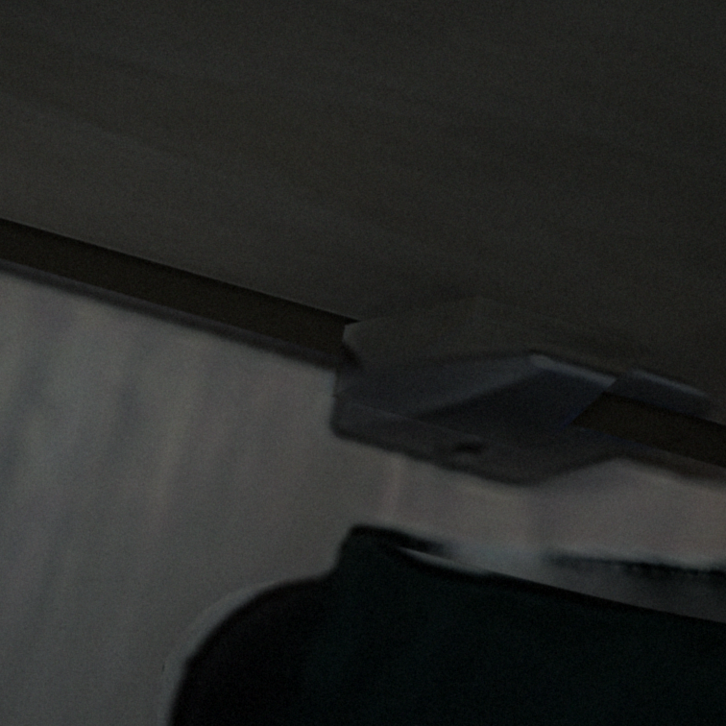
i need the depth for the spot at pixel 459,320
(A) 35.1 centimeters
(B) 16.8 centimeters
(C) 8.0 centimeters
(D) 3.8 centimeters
A
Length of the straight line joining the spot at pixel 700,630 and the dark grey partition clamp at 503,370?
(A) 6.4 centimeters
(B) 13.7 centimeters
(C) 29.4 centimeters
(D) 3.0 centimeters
A
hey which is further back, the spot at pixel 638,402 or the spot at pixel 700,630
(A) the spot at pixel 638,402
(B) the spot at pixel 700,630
A
